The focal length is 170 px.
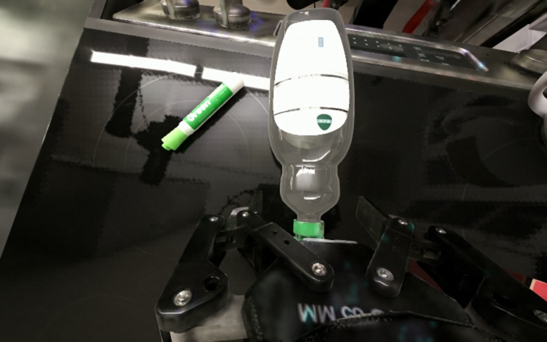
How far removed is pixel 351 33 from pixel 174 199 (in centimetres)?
36.0

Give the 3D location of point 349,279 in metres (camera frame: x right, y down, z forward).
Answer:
(0.031, 0.045, 0.071)

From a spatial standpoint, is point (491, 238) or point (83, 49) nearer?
point (491, 238)

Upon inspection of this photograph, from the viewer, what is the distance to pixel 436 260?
103mm

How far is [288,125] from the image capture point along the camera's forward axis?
0.534ft

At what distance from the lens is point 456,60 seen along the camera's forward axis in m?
0.250

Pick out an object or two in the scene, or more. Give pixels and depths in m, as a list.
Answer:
- clear bottle [316,54]: 0.164 m
- stove knob [237,15]: 0.228 m
- green marker [210,107]: 0.200 m

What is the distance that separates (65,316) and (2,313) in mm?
72

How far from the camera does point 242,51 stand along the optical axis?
8.87 inches

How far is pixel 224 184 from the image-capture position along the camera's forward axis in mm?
205

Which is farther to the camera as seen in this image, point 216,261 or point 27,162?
point 27,162

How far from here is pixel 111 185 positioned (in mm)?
207

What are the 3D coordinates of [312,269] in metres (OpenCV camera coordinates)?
(0.015, 0.039, 0.068)

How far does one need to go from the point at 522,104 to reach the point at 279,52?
0.997 ft

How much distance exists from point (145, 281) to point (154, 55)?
11.03 inches

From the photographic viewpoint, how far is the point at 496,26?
850 millimetres

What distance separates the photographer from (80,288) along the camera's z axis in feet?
0.635

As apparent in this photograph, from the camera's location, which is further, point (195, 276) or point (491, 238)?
point (491, 238)
